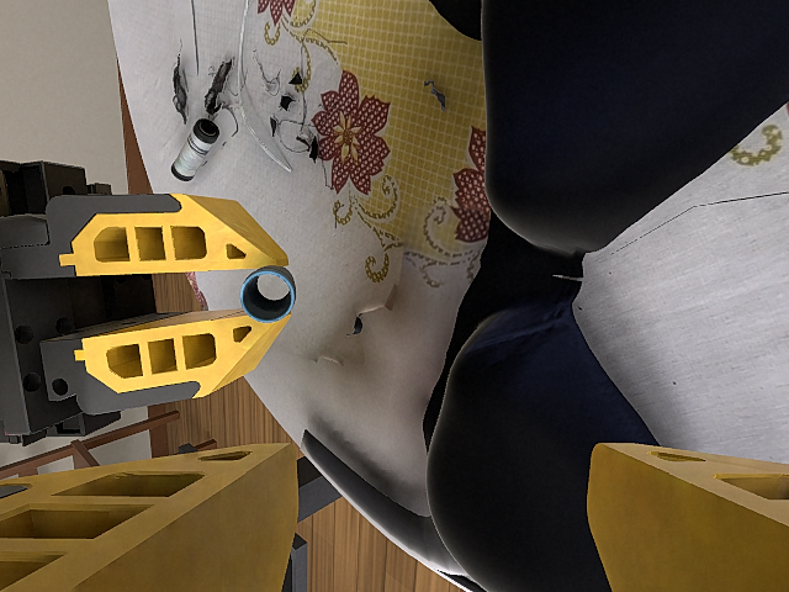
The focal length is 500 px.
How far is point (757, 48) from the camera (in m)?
0.124
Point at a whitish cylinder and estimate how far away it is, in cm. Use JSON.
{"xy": [183, 172], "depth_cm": 41.8}
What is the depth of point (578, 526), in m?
0.169
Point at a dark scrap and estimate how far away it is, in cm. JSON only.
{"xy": [211, 104], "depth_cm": 38.8}
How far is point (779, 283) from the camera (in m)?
0.173
